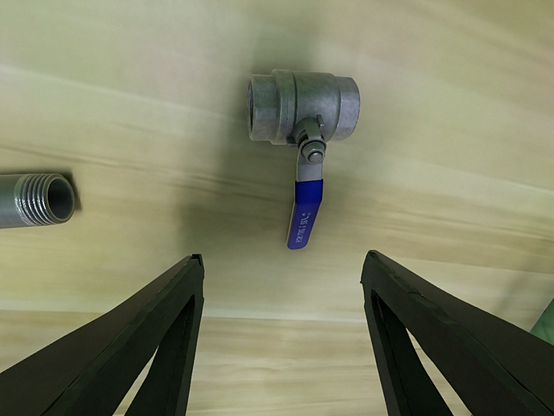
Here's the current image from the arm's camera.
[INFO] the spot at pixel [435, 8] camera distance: 17.9 cm.
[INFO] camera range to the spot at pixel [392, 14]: 17.6 cm.
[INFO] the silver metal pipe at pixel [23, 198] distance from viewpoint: 14.7 cm.
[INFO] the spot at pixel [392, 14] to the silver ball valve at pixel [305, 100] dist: 9.7 cm.
